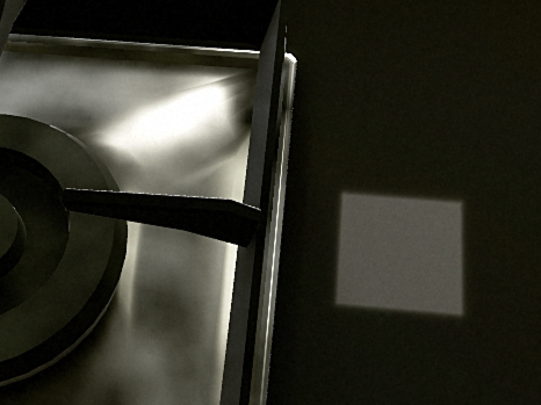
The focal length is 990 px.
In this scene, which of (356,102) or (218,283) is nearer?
(218,283)

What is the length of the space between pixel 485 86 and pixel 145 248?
0.17 metres

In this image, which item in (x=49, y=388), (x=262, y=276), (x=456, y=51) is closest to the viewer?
(x=49, y=388)

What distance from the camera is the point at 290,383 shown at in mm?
372

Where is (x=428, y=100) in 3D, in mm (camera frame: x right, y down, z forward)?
(69, -44, 432)

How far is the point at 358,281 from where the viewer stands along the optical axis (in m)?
0.39

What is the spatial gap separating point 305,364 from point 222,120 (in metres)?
0.11

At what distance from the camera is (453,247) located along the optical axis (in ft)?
1.31

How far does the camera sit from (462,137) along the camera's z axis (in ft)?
1.39

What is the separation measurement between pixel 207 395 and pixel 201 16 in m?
0.15

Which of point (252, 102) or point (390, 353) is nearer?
point (390, 353)

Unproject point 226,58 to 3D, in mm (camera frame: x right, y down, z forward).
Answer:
(-19, -63, 434)

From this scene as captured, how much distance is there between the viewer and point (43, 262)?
365 mm

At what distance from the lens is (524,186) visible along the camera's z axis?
41.2 centimetres

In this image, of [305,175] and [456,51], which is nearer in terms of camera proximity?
[305,175]

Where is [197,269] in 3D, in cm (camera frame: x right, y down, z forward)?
(-2.8, 2.6, 38.7)

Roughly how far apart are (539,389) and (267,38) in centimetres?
16.9

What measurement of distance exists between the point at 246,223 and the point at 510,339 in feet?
0.40

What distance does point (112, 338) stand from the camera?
36.4 centimetres

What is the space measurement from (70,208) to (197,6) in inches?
4.34

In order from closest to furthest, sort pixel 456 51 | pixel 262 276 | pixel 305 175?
pixel 262 276 < pixel 305 175 < pixel 456 51

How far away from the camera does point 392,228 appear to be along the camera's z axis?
15.85 inches

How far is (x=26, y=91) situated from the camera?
42.7 cm
